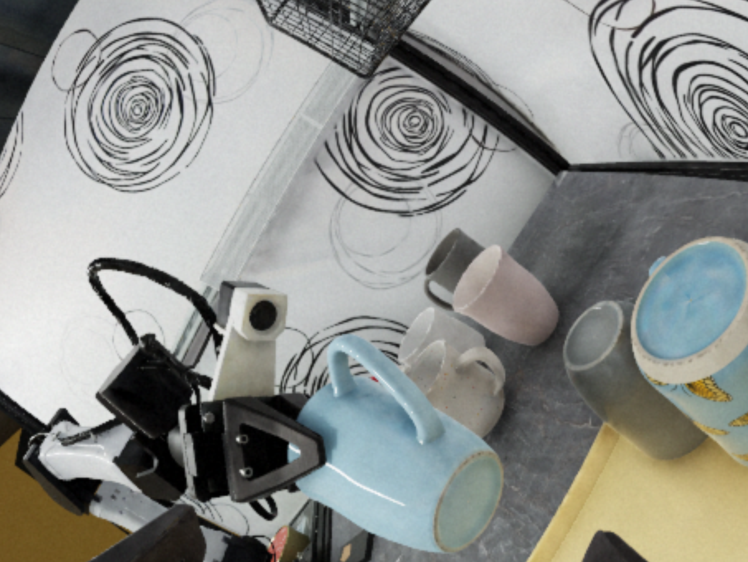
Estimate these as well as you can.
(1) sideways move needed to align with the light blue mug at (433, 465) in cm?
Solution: right 1.7 centimeters
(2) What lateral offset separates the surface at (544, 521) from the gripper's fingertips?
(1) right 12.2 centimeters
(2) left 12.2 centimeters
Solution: 1
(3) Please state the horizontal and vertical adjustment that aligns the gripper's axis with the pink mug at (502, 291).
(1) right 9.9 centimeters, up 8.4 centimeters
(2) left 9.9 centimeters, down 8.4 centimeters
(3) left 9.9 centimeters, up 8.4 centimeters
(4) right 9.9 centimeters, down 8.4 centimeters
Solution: 4
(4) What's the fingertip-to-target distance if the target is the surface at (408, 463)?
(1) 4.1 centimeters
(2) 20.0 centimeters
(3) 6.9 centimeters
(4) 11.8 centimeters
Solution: 4
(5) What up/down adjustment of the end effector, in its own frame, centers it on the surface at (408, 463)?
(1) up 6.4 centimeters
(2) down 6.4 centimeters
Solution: 2
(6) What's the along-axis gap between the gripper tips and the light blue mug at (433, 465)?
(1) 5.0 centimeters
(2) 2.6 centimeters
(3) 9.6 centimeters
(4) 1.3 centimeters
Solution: 3
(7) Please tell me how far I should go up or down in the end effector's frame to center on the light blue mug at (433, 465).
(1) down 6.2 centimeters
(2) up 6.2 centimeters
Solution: 1
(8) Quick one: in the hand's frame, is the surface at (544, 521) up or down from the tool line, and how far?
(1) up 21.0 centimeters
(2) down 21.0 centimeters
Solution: 2
